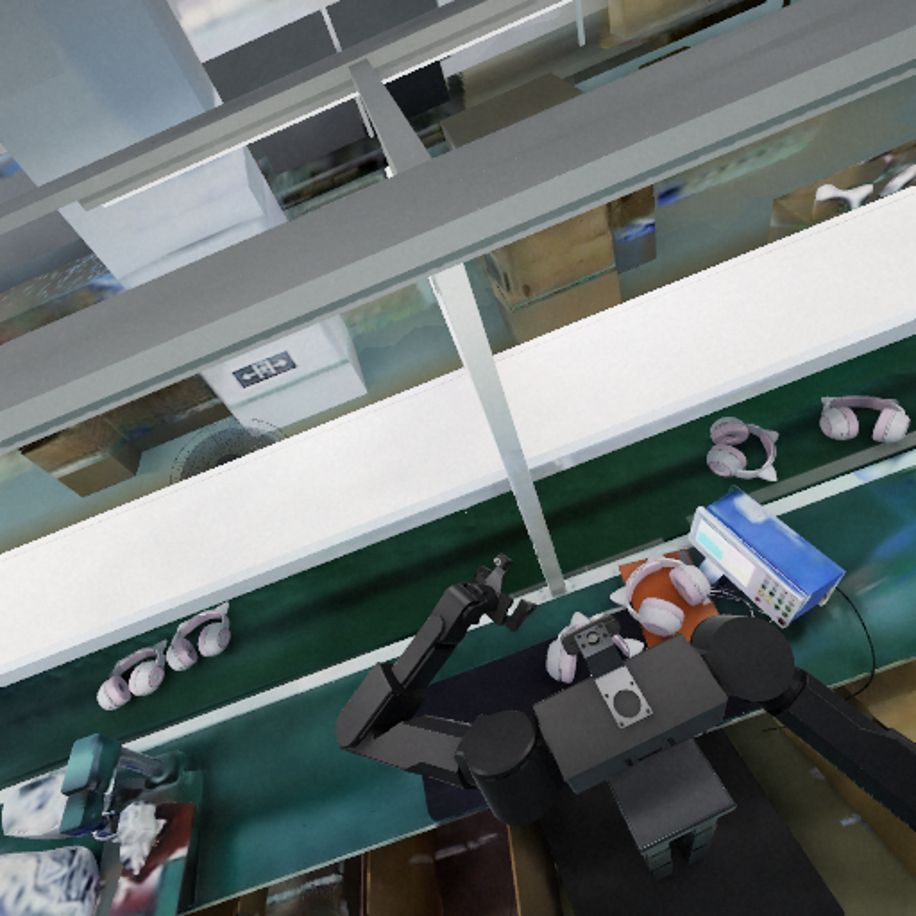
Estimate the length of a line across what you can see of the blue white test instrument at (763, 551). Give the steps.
Actual span ≈ 18.3 cm
Edges: (737, 585), (786, 524)
Span in the image = √((786 − 737)² + (585 − 524)²) = 78 px
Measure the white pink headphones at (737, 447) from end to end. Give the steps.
Actual span ≈ 17.1 cm
Edges: (714, 445), (776, 451)
Span in the image = √((776 − 714)² + (451 − 445)²) = 62 px
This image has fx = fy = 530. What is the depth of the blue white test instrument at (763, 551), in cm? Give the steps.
Depth = focal length × actual span / span in the image = 530 × 18.3 / 78 = 124.3 cm
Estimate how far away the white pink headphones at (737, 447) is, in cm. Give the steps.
Depth = focal length × actual span / span in the image = 530 × 17.1 / 62 = 146.2 cm
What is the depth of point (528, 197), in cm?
42.4
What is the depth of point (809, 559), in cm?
113.8
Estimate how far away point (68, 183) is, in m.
1.04
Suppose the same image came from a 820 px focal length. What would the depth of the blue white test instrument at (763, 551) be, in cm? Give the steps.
Depth = focal length × actual span / span in the image = 820 × 18.3 / 78 = 192.4 cm
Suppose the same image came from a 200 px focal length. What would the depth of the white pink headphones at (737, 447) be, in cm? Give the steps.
Depth = focal length × actual span / span in the image = 200 × 17.1 / 62 = 55.2 cm
